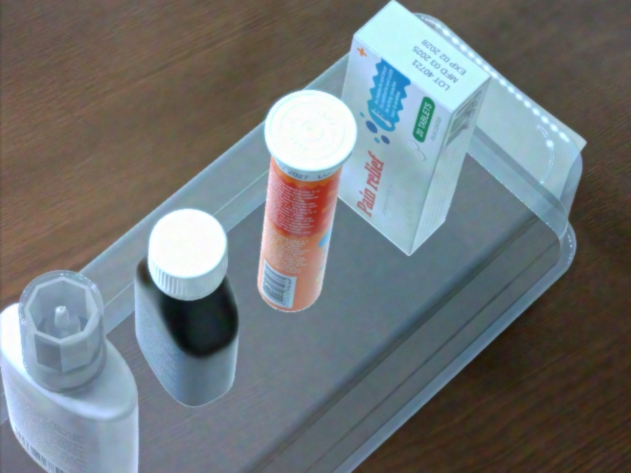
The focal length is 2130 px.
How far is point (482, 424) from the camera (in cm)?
100.0
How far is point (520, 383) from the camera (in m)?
1.01
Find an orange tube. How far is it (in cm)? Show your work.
Pixel: (296, 257)
Opposite edges: (263, 231), (329, 241)
Apparent size = √((329 − 263)² + (241 − 231)²) = 67 px
Physical size ≈ 2.7 cm
Distance = focal length × physical size ÷ apparent size = 2130 × 2.7 ÷ 67 = 85.8 cm
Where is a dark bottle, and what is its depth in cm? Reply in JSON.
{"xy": [177, 352], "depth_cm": 83.3}
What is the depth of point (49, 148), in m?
1.04
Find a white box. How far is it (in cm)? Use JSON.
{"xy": [394, 77], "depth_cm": 83.1}
